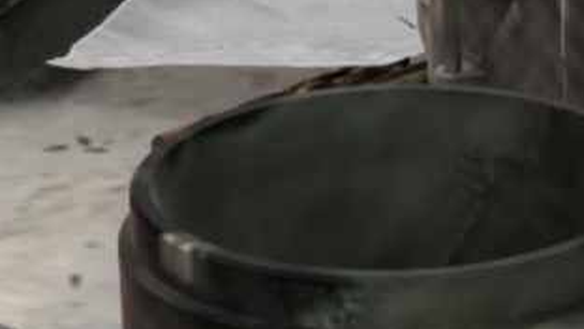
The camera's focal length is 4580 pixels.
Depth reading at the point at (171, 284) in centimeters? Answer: 97 cm.
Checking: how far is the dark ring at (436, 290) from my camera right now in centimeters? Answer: 94 cm.
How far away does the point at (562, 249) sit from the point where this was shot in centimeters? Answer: 95 cm.
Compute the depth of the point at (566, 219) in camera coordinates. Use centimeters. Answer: 103 cm.
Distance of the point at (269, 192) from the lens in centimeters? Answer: 104 cm.
